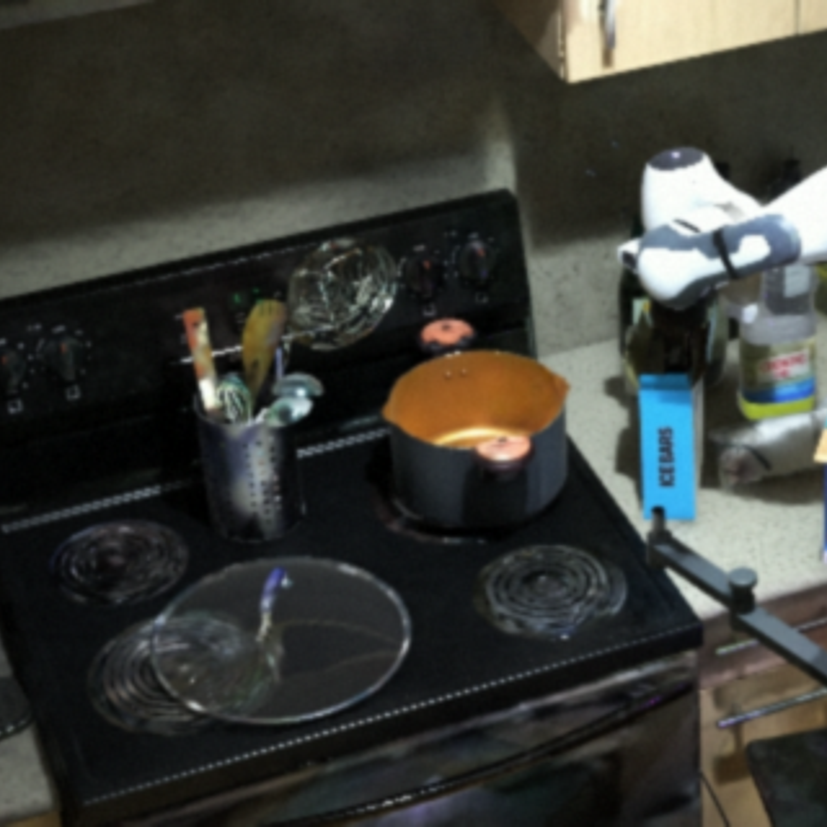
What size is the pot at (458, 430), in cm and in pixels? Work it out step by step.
Physical size ≈ 25.0 cm
Opposite edges: (390, 393), (565, 477)
Size in pixels = √((565 - 390)² + (477 - 393)²) = 194 px
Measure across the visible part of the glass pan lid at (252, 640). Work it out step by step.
Physical size ≈ 30.8 cm
Opposite edges: (149, 640), (410, 640)
Size in pixels = 410 - 149 = 261 px
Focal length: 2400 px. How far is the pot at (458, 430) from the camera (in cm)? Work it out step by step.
Distance = focal length × physical size / size in pixels = 2400 × 25.0 / 194 = 309.3 cm
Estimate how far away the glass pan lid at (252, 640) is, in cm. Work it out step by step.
Distance = focal length × physical size / size in pixels = 2400 × 30.8 / 261 = 283.2 cm
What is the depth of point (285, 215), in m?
3.152
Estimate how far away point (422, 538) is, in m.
3.017
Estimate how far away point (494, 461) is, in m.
2.889
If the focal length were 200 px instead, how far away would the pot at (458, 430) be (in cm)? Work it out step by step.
Distance = focal length × physical size / size in pixels = 200 × 25.0 / 194 = 25.8 cm
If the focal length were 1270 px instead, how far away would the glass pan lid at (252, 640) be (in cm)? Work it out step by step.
Distance = focal length × physical size / size in pixels = 1270 × 30.8 / 261 = 149.9 cm
